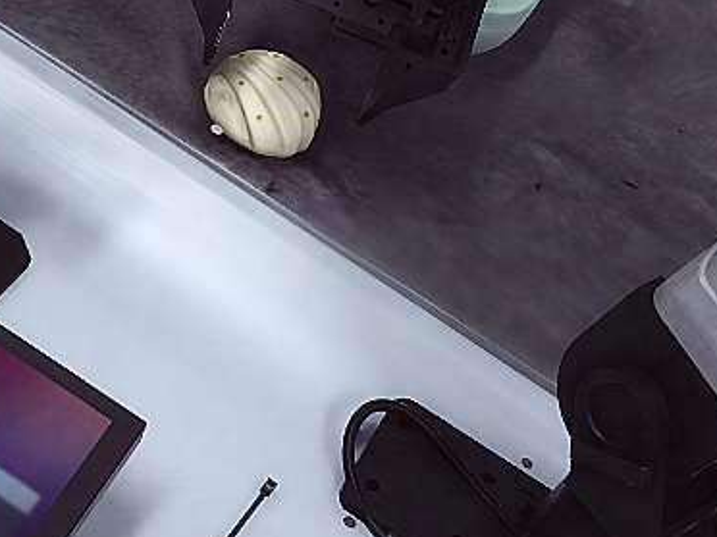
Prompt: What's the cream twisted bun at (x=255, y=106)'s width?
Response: 0.056 m.

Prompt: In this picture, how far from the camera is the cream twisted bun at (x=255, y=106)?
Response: 0.817 m.

